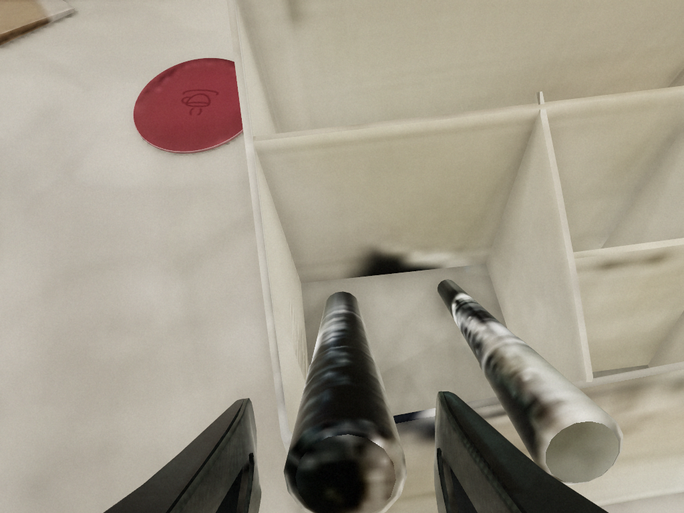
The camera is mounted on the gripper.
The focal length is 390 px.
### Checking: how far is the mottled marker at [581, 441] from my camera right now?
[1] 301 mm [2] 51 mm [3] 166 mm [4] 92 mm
4

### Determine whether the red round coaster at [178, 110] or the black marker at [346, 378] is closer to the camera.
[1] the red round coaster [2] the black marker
2

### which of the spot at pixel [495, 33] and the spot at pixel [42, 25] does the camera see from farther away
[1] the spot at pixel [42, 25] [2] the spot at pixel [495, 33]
1

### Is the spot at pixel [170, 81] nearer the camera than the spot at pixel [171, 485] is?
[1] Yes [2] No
2

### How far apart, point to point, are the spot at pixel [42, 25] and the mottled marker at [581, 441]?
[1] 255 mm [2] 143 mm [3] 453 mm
3

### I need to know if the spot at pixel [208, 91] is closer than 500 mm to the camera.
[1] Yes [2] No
1

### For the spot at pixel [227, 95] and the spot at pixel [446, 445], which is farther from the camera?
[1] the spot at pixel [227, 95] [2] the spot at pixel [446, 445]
1

